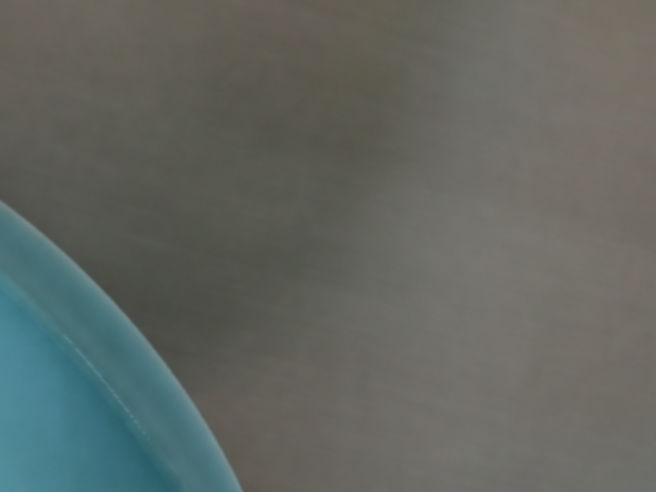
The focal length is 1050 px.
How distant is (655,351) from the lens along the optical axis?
0.276 meters

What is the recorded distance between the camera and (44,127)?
22.8 cm

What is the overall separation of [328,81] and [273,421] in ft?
0.301

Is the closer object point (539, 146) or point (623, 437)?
point (539, 146)

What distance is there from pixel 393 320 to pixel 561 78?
0.071 m

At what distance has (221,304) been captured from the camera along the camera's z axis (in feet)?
0.831

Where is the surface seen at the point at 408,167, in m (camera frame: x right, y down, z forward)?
(0.018, -0.018, 0.244)

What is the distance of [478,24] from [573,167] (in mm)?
43

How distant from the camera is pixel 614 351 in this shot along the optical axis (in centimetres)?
27.5

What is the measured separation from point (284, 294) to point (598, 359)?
0.084m

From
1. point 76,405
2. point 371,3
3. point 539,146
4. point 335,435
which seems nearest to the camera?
point 76,405

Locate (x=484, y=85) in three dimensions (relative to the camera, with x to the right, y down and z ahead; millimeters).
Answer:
(35, -36, 237)

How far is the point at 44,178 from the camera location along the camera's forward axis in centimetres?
23.3

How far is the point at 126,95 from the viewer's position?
227mm

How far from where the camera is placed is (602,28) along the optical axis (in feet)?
0.772

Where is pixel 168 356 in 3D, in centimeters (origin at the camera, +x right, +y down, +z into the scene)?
(-4.0, 2.8, 25.8)

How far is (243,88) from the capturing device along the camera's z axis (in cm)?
23.0

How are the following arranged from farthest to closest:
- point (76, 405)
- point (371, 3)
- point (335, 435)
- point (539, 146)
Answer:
point (335, 435), point (539, 146), point (371, 3), point (76, 405)

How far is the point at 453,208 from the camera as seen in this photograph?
250 mm

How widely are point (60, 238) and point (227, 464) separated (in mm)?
116

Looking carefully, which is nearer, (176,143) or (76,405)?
(76,405)

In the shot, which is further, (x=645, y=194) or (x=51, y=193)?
(x=645, y=194)

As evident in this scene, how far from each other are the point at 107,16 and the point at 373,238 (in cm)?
8.1
